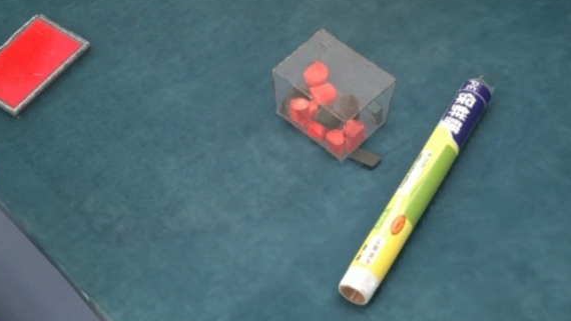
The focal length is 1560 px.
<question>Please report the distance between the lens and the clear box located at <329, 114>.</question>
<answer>1.7 meters</answer>
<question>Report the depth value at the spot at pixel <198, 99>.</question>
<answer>1.8 meters</answer>
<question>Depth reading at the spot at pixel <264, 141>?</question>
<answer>1.7 meters</answer>
